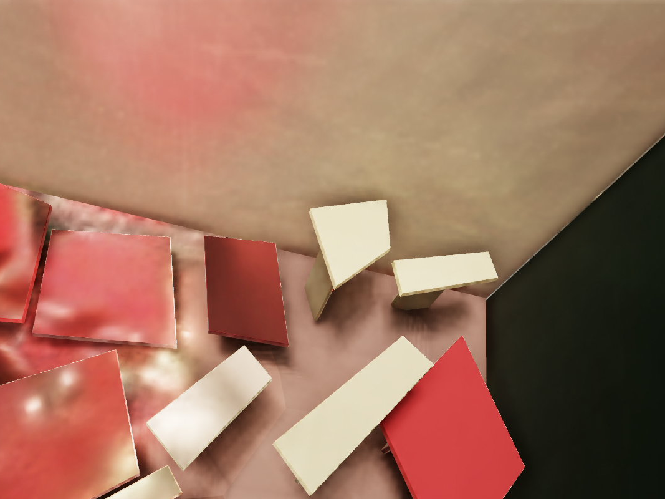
> Let me check the distance from the spot at pixel [440, 316] to the dark red rectangular block near [254, 279].
7.7cm
> From this vantage point, how far off is the dark red rectangular block near [254, 279]?
14.5cm
> What is the direct line distance between the spot at pixel [93, 393] and the spot at pixel [243, 218]?
7.5cm
> What depth would a depth sensor at the camera report for the spot at pixel [440, 316]?
18.2cm
> Would you say the spot at pixel [243, 218] sits under 10cm away from the camera? Yes or no?
No
> Estimate the distance that separates the spot at pixel [249, 128] and the spot at pixel [4, 47].
6.5cm
> Does the spot at pixel [93, 393] sit beyond the 30cm mark from the camera? Yes or no?
No
